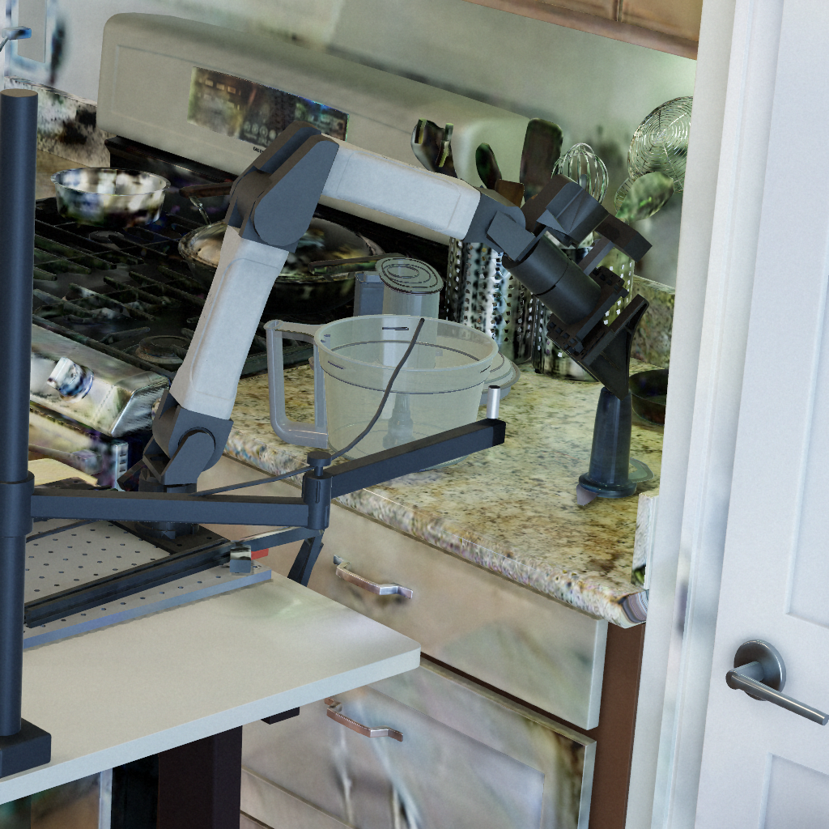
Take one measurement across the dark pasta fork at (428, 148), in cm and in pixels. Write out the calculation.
Actual size ≈ 5.0 cm
Edges: (412, 150), (450, 147)
Size in the image = √((450 − 412)² + (150 − 147)²) = 38 px
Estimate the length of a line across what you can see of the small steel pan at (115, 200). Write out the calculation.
Actual size ≈ 15.3 cm
Edges: (56, 197), (164, 197)
Size in the image = 164 − 56 = 108 px
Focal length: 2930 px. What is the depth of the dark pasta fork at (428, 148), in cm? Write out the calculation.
Distance = focal length × actual size ÷ size in the image = 2930 × 5.0 ÷ 38 = 385.5 cm
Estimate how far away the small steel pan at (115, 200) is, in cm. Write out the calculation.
Distance = focal length × actual size ÷ size in the image = 2930 × 15.3 ÷ 108 = 415.1 cm
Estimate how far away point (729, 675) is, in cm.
287.6
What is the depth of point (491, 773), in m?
3.253
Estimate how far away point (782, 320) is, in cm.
281.2
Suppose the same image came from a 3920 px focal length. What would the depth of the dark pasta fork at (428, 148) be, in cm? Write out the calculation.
Distance = focal length × actual size ÷ size in the image = 3920 × 5.0 ÷ 38 = 515.8 cm
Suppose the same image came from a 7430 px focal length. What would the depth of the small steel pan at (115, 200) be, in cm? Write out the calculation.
Distance = focal length × actual size ÷ size in the image = 7430 × 15.3 ÷ 108 = 1052.6 cm
